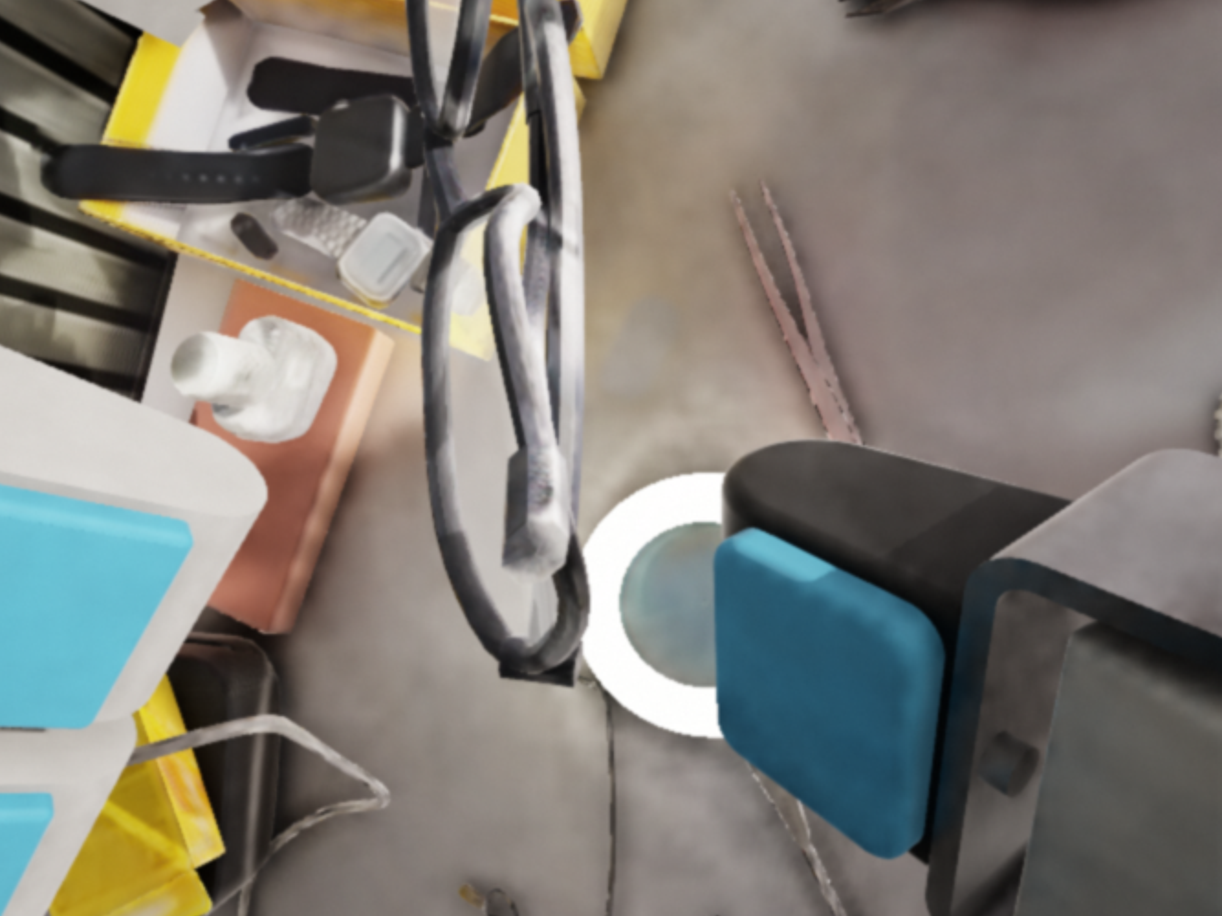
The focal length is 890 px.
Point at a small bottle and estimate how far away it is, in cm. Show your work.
Pixel: (288, 394)
Edges: (252, 439), (298, 324)
Span in the image = sqrt((298 - 252)^2 + (439 - 324)^2) = 124 px
Real span ≈ 4.1 cm
Depth = focal length * real span / span in the image = 890 * 4.1 / 124 = 29.4 cm
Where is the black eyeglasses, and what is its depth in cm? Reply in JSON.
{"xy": [482, 510], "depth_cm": 11.0}
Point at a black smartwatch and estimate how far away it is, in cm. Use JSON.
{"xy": [349, 152], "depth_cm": 31.8}
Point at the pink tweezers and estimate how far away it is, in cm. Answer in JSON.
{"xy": [812, 358], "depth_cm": 28.6}
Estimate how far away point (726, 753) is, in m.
0.29
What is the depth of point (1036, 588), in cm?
5.0
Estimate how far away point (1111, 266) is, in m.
0.27
